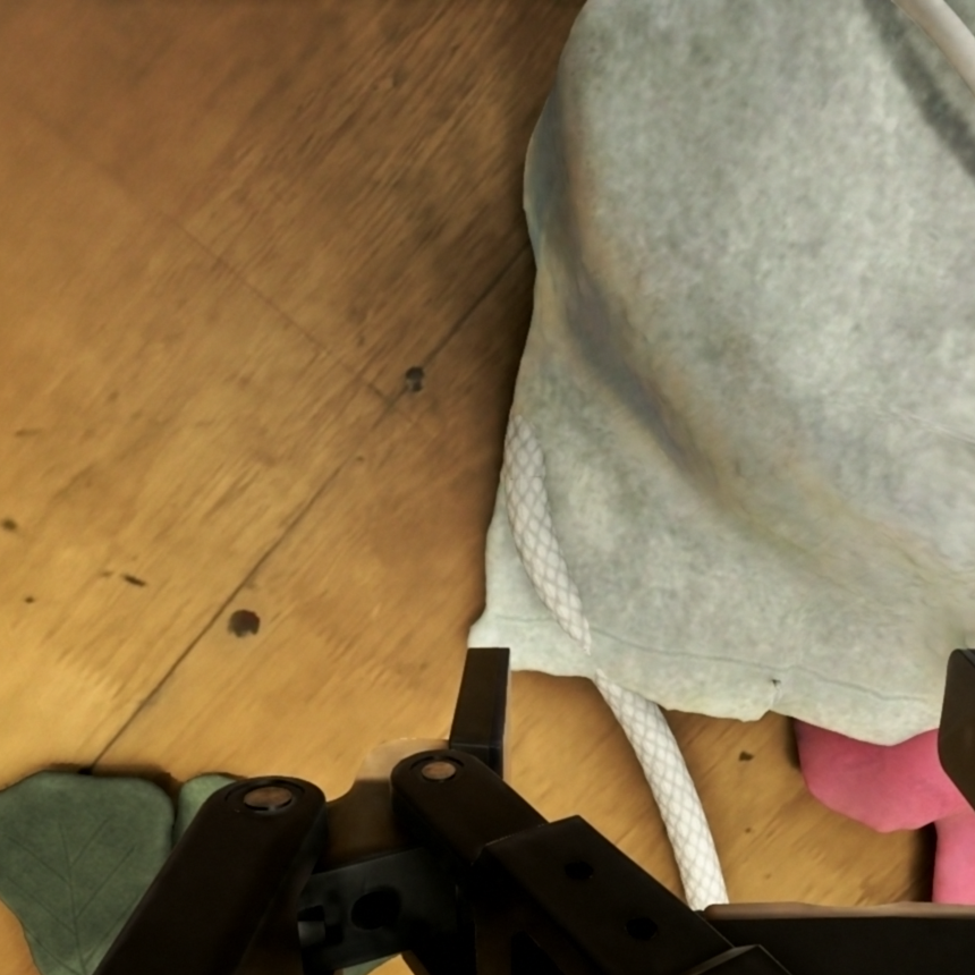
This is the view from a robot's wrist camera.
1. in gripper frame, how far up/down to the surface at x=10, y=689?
Down: 57 millimeters.
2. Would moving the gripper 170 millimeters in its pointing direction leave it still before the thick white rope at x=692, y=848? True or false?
False.
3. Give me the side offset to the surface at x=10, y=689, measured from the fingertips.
Left: 193 millimeters.
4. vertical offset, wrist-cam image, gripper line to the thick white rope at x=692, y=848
Down: 116 millimeters.
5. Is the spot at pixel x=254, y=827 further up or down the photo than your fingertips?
Down.
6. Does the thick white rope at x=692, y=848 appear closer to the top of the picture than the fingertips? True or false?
False.
